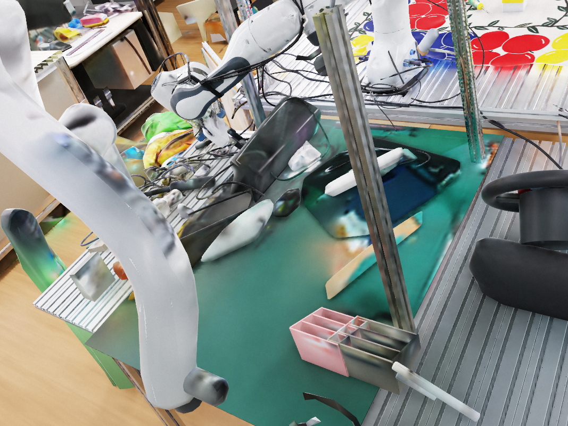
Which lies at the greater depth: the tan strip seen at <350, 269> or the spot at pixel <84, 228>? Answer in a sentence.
The spot at pixel <84, 228> is deeper.
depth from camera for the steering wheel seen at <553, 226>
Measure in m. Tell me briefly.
0.99 m.
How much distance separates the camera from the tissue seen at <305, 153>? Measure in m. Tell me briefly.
1.61 m, roughly.
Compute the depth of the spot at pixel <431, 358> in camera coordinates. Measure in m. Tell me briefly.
1.04 m.
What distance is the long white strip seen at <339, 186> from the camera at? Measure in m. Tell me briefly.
About 1.44 m.
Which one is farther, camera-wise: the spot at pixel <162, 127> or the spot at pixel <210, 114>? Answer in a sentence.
The more distant is the spot at pixel <162, 127>.
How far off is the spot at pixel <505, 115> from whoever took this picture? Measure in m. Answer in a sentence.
The spot at pixel <505, 115> sits about 1.48 m away.
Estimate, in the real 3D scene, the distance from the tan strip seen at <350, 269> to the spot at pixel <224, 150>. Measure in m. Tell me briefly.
Approximately 0.71 m.
